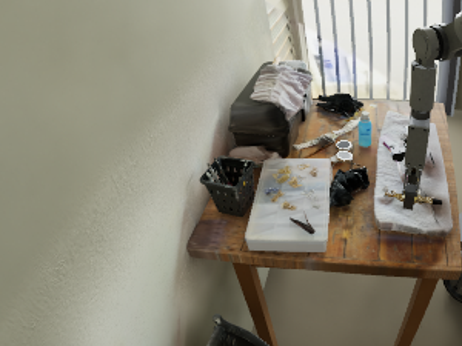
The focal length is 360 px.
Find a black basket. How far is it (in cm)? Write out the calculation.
Position in the image: (241, 199)
Opposite edges: (222, 213), (231, 156)
Size in the image = sqrt((231 - 222)^2 + (213 - 156)^2) = 58 px
Physical size: about 14.5 cm
Depth = focal length * physical size / size in the image = 360 * 14.5 / 58 = 90.0 cm
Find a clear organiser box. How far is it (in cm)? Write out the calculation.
Position in the image: (265, 226)
Opposite edges: (252, 203), (329, 206)
Size in the image = sqrt((329 - 252)^2 + (206 - 203)^2) = 77 px
Physical size: about 18.2 cm
Depth = focal length * physical size / size in the image = 360 * 18.2 / 77 = 85.1 cm
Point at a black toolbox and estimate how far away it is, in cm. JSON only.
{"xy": [251, 126], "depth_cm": 100.4}
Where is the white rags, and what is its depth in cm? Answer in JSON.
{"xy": [279, 89], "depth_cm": 98.1}
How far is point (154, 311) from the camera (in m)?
0.730
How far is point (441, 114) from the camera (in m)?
1.093
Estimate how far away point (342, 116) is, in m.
1.176
